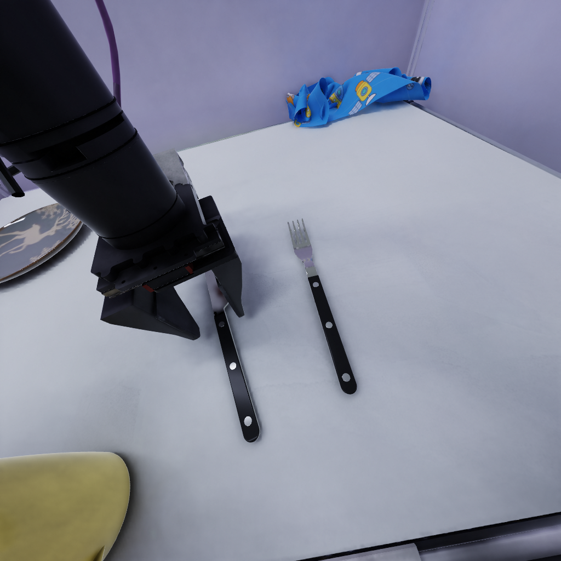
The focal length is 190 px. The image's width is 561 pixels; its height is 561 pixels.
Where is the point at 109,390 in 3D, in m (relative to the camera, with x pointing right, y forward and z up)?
(-0.171, 0.193, -0.110)

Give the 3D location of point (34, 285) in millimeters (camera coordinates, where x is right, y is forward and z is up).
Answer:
(-390, 305, -7)

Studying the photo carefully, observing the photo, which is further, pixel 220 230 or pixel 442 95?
pixel 442 95

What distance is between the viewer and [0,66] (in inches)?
2.49

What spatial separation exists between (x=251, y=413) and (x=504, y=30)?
27.37 inches

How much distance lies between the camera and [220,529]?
0.129m

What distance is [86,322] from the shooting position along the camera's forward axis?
0.807 feet

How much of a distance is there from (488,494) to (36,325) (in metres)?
0.481

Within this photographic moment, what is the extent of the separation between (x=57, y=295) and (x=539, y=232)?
62.3 centimetres

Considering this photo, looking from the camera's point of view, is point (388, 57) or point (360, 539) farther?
point (388, 57)

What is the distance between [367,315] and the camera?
7.62 inches

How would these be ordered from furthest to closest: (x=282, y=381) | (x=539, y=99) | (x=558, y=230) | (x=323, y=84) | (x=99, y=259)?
(x=323, y=84)
(x=539, y=99)
(x=558, y=230)
(x=282, y=381)
(x=99, y=259)

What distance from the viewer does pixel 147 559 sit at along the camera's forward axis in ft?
0.418

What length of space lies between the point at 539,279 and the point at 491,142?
12.28 inches

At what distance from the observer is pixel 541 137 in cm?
31.8

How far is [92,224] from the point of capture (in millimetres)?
109

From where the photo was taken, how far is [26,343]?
243mm

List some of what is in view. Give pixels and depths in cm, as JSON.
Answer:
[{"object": "blue patterned cloth", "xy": [324, 108], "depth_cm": 44.7}, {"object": "fork", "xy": [337, 353], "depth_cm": 17.2}, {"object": "knife", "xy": [228, 348], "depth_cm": 19.1}]
